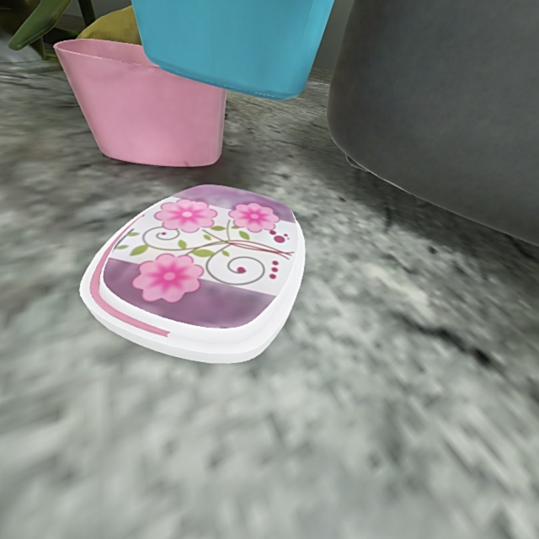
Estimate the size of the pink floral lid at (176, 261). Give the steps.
Real size ≈ 14.2 cm
Endpoints: (109, 239), (294, 301)
Size in the image = √((294 − 109)² + (301 − 239)²) = 195 px
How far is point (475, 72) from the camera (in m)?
0.173
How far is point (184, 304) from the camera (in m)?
0.136
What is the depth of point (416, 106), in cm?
20.6
